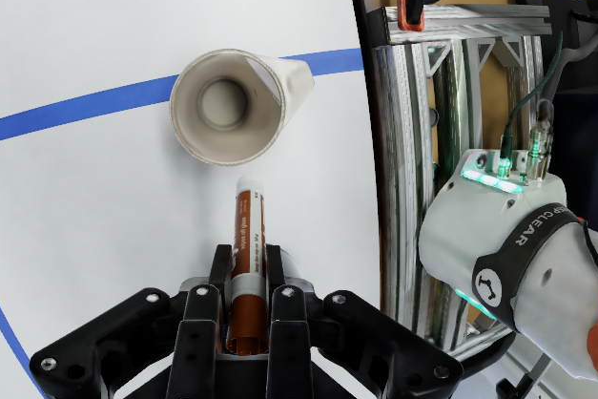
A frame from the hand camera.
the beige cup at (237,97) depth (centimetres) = 34
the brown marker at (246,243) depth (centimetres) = 17
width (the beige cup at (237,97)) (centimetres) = 9
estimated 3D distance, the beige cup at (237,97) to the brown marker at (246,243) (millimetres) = 193
